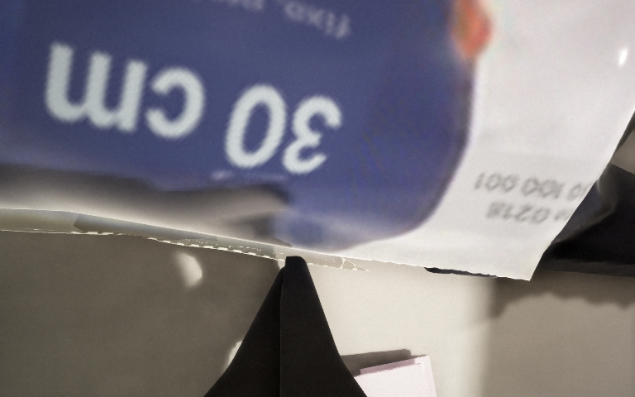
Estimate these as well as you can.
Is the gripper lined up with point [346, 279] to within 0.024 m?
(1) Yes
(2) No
1
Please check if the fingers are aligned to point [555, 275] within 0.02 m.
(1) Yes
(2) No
2
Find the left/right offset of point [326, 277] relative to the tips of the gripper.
right by 0.006 m
